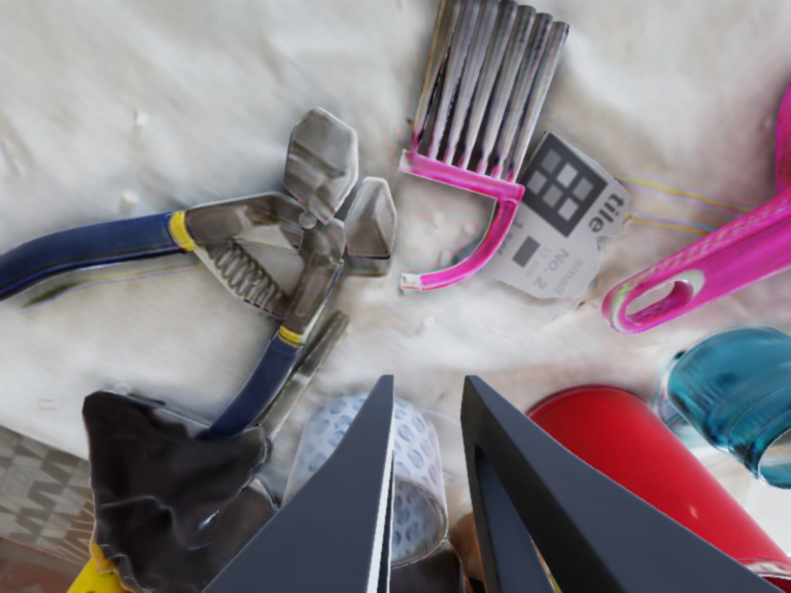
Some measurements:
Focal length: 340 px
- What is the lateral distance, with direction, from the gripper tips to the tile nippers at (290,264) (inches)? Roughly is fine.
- 2 in to the left
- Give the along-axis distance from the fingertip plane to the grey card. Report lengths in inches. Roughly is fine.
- ~3 in
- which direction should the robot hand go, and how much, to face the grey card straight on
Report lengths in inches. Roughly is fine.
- 3 in to the right, then 0 in up
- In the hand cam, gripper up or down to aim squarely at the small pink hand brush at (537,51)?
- up
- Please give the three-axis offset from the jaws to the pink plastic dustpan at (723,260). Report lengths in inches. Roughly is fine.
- 5 in to the right, then 1 in up, then 2 in forward
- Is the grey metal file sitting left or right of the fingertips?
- left
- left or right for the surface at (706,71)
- right
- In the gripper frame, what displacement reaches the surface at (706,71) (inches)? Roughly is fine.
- 4 in to the right, then 3 in up, then 4 in forward
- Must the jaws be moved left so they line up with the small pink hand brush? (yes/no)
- no
